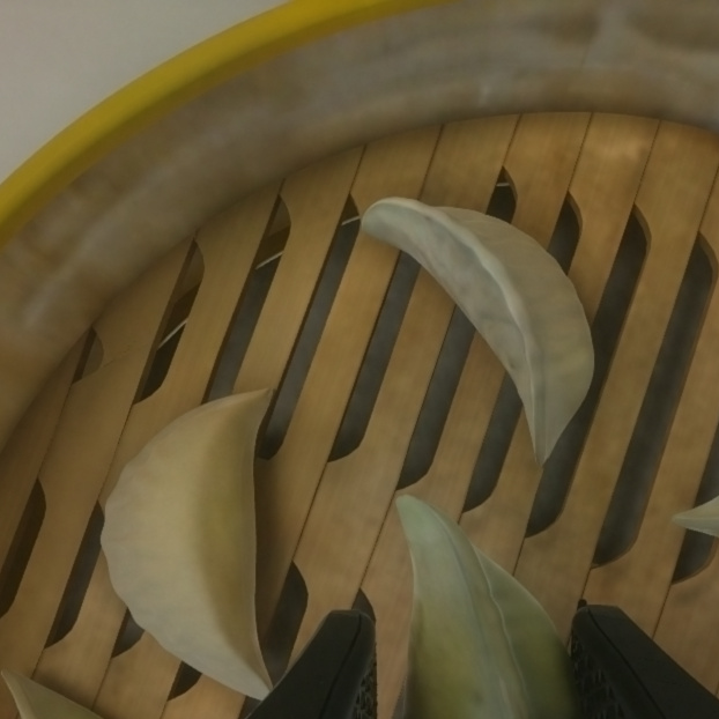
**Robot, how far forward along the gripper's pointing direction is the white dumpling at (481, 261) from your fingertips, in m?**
Looks like 0.050 m.

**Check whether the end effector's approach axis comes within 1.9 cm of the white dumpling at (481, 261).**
nope

